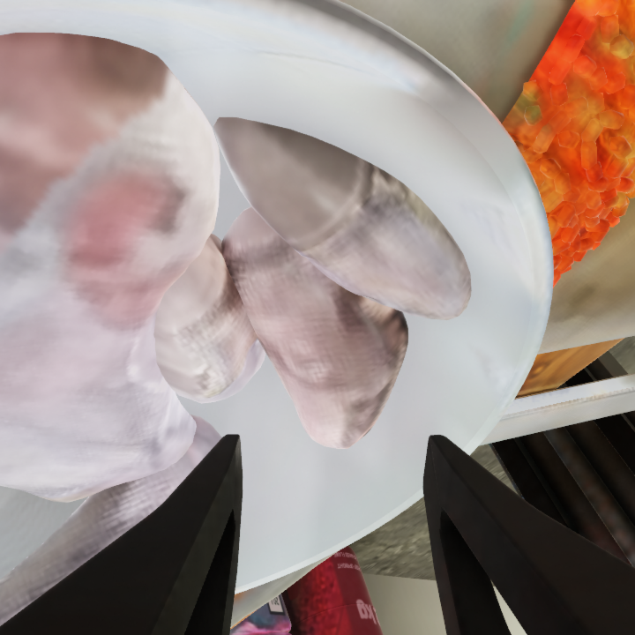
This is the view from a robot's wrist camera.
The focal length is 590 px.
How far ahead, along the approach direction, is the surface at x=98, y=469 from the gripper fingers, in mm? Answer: roughly 14mm
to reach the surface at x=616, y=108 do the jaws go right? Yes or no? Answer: yes
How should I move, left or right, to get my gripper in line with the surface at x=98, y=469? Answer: left
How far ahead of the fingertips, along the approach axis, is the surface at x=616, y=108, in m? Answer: roughly 0.047m
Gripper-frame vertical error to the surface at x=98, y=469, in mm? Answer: 16mm down
